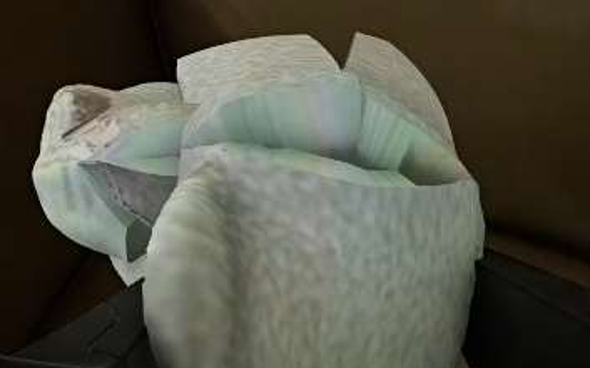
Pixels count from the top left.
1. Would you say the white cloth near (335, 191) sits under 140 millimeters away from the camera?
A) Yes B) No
A
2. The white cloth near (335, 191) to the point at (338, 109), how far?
18 millimeters
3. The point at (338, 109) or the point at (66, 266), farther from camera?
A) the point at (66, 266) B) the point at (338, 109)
A
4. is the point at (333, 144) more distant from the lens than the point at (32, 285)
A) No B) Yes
A
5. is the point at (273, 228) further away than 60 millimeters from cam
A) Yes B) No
A
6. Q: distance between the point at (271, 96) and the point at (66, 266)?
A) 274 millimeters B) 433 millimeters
B
